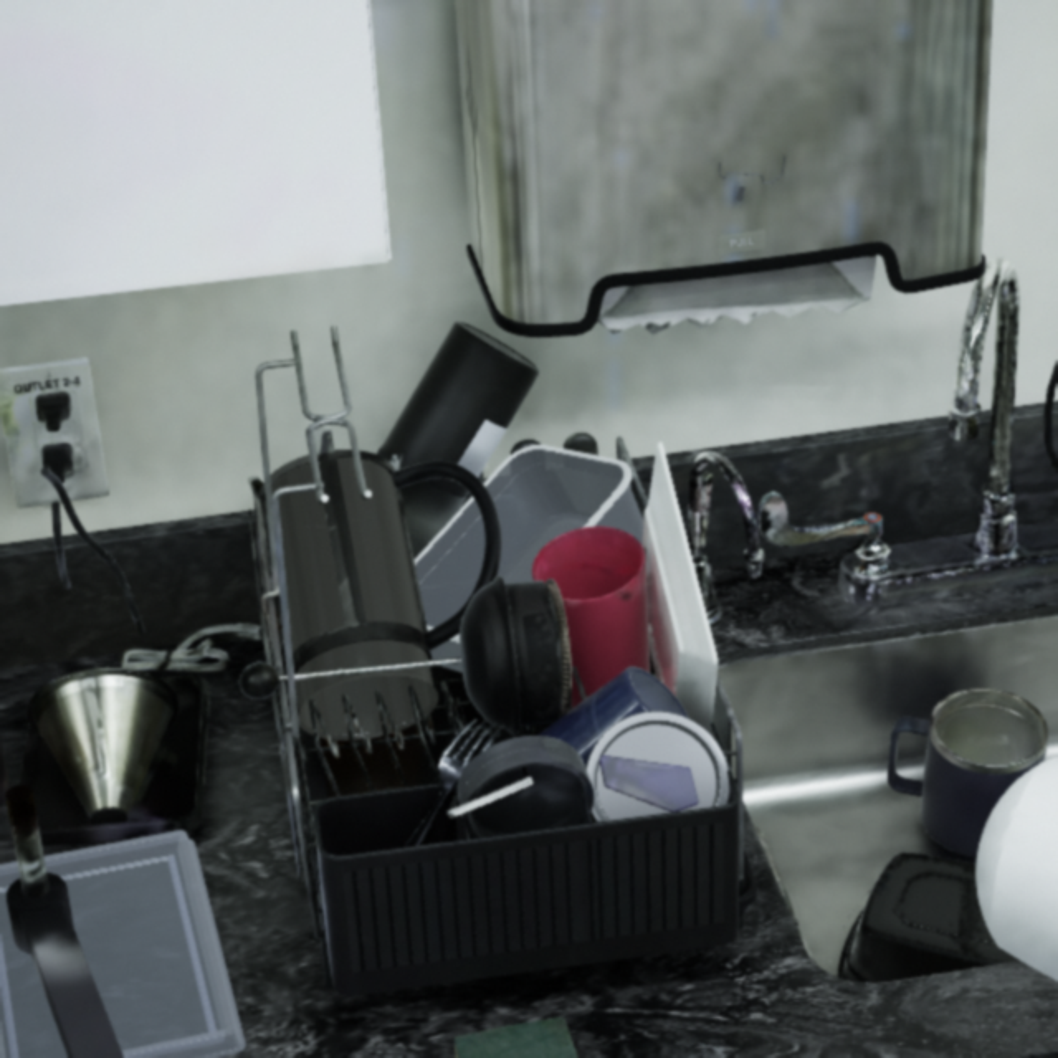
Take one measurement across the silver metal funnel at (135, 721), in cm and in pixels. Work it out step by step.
Physical size ≈ 9.7 cm
Endpoints: (61, 768), (176, 696)
Size in pixels = √((176 − 61)² + (768 − 696)²) = 136 px
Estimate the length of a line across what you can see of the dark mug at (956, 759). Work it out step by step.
Physical size ≈ 11.4 cm
Endpoints: (920, 809), (1006, 691)
Size in pixels = √((1006 − 920)² + (809 − 691)²) = 146 px
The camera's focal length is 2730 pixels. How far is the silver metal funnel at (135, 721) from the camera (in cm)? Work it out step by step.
Distance from the camera = focal length × physical size ÷ size in pixels = 2730 × 9.7 ÷ 136 = 194.7 cm
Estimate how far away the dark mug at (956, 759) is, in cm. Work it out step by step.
Distance from the camera = focal length × physical size ÷ size in pixels = 2730 × 11.4 ÷ 146 = 213.2 cm
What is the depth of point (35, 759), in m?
2.00
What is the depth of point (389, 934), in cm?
168.0
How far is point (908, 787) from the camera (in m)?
2.14
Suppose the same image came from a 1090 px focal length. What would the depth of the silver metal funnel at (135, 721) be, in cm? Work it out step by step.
Distance from the camera = focal length × physical size ÷ size in pixels = 1090 × 9.7 ÷ 136 = 77.7 cm
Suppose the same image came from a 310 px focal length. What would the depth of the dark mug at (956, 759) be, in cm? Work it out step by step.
Distance from the camera = focal length × physical size ÷ size in pixels = 310 × 11.4 ÷ 146 = 24.2 cm
